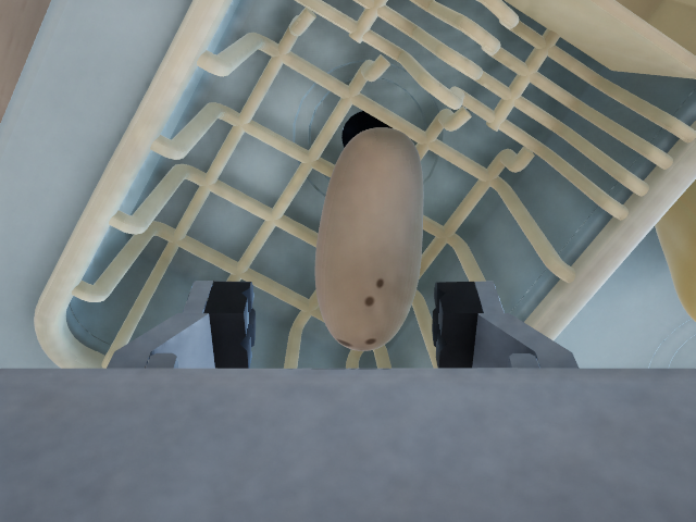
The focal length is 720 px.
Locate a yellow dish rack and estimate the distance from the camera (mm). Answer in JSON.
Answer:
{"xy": [624, 41], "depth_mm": 180}

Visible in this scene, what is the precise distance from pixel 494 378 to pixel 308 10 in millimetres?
122

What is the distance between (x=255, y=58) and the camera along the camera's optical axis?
227mm

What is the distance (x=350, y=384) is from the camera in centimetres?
13.1

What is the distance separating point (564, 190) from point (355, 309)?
0.07 meters

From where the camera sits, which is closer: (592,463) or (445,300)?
(592,463)

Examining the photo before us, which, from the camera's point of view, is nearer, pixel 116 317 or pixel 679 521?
pixel 679 521

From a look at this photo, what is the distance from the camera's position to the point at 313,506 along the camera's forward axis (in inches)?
4.24

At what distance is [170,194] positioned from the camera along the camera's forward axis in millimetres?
218

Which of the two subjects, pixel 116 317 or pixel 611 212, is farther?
pixel 116 317

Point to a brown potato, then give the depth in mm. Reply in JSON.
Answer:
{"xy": [356, 244], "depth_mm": 218}

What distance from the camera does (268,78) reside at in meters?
0.22

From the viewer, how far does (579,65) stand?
0.21 meters

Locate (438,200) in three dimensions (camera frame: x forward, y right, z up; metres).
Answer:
(0.251, 0.032, 0.021)

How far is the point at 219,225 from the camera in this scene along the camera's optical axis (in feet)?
0.83

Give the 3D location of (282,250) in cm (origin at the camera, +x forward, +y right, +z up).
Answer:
(26.0, -2.4, 0.4)

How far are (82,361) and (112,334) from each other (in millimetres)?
15

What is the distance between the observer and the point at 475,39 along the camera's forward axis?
18.0 centimetres

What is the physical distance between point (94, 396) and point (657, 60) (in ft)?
0.50
